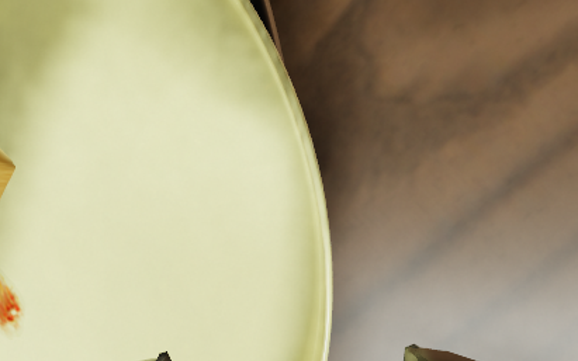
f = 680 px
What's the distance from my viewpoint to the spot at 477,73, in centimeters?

15.3 cm

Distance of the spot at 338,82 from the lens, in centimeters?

16.1 cm

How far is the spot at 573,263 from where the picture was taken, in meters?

0.157 m

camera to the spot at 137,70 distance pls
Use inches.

5.8 in

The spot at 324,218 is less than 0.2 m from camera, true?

yes

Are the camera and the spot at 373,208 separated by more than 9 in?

no

